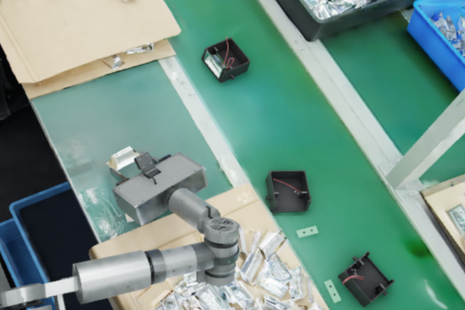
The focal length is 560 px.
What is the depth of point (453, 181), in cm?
134.5
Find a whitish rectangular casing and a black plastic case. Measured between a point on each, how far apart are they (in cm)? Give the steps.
Whitish rectangular casing: pixel (246, 301), depth ≈ 108.7 cm
Black plastic case: pixel (360, 279), depth ≈ 114.6 cm
Gap across the image ≈ 23.3 cm
Depth gap = 114.6 - 108.7 = 5.9 cm
Total distance = √(gap across the image² + depth gap²) = √(23.3² + 5.9²) = 24.0 cm
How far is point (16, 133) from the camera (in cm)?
196.2
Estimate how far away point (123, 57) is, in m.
1.291
